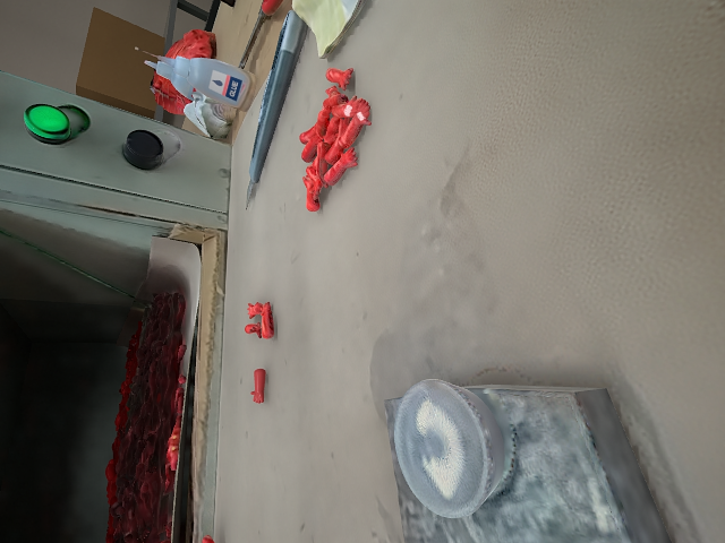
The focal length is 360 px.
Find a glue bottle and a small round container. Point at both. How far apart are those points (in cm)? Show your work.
Glue bottle: pixel (239, 85), depth ≈ 33.3 cm
Small round container: pixel (445, 459), depth ≈ 7.9 cm
Difference across the image ≈ 25.0 cm
Depth difference = 33.3 − 7.9 = 25.4 cm
Total distance = √(difference across the image² + depth difference²) = √(25.0² + 25.4²) = 35.6 cm
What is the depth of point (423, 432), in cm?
8.5
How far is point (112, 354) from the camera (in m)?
0.88
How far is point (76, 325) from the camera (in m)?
0.67
